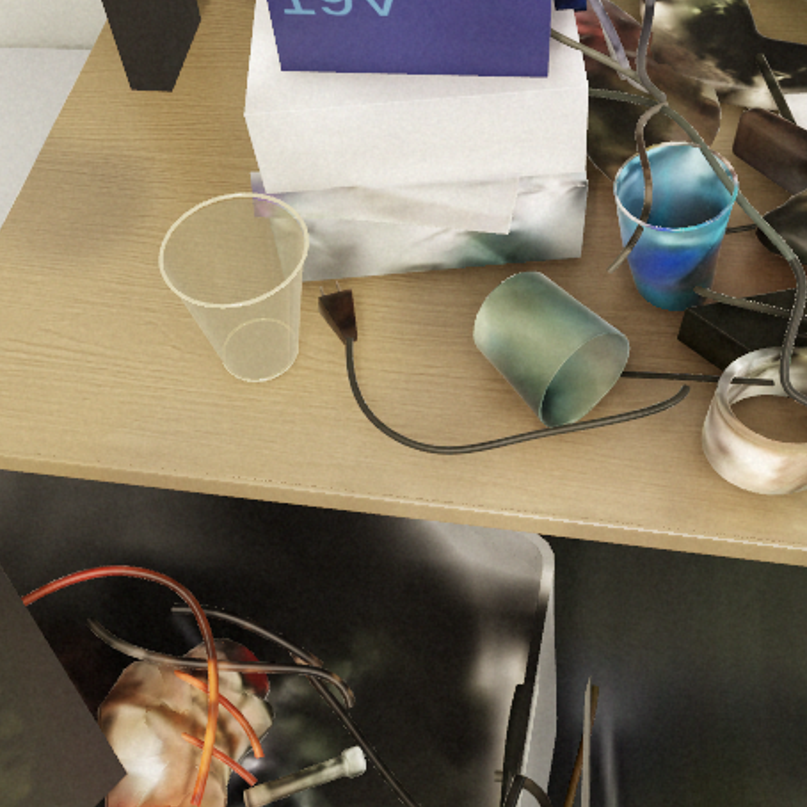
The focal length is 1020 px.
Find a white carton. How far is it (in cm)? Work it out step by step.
Location: (422, 116)
Opposite edges: (247, 80), (586, 114)
Size in the image = sqrt((586 - 247)^2 + (114 - 80)^2) = 341 px
Actual size: about 22.9 cm
Distance = focal length * actual size / size in the image = 1020 * 22.9 / 341 = 68.5 cm
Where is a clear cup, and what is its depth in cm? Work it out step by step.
Location: (240, 240)
Opposite edges: (163, 278), (300, 292)
Size in the image = sqrt((300 - 163)^2 + (292 - 278)^2) = 138 px
Actual size: about 8.9 cm
Distance = focal length * actual size / size in the image = 1020 * 8.9 / 138 = 65.8 cm
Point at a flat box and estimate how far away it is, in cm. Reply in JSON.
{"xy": [363, 244], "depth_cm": 75.2}
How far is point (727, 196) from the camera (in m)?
0.678
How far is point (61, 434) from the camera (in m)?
0.728
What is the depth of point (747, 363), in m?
0.640
